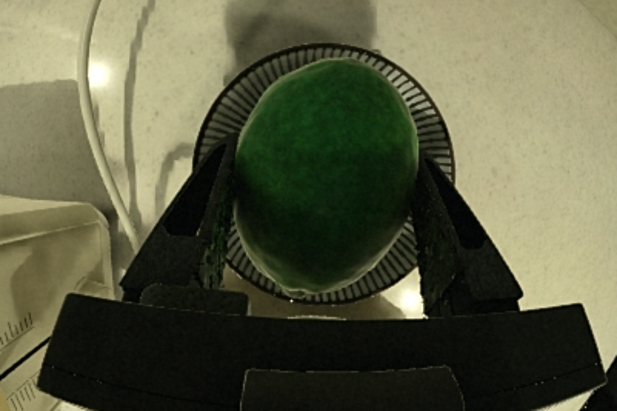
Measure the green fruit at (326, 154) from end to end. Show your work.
Actual size ≈ 7.2 cm
Edges: (326, 58), (326, 292)
Size in the image = 292 - 58 = 234 px
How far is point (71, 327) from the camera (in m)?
0.041
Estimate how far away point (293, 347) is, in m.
0.043
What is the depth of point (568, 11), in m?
0.162
